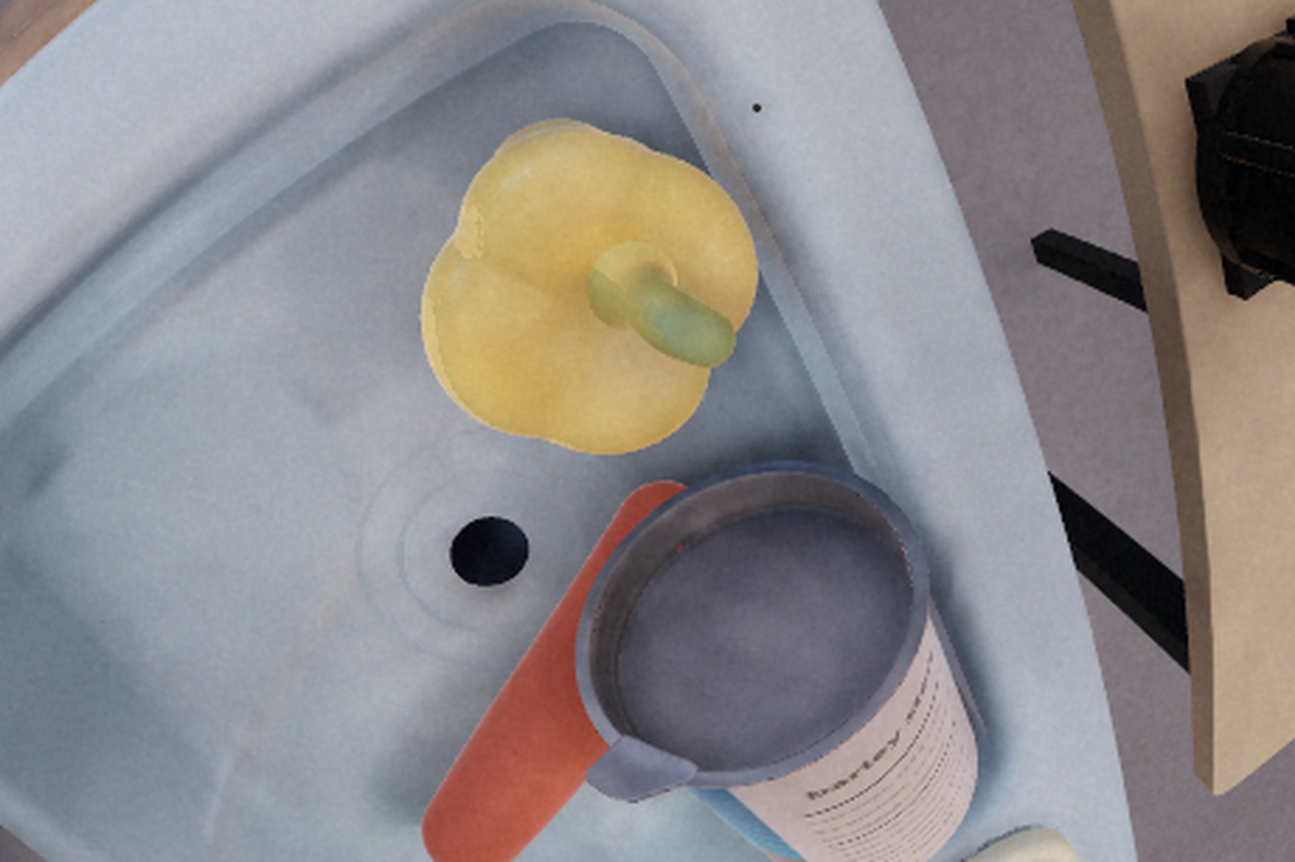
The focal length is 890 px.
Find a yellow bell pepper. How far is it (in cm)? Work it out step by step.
Position in the image: (526, 290)
Endpoints: (526, 437), (650, 148)
Size in the image = √((650 - 526)² + (437 - 148)²) = 314 px
Physical size ≈ 4.5 cm
Depth = focal length × physical size / size in the image = 890 × 4.5 / 314 = 12.8 cm
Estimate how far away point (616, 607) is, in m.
0.173
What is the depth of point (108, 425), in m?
0.153
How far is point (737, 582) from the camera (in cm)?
17.1
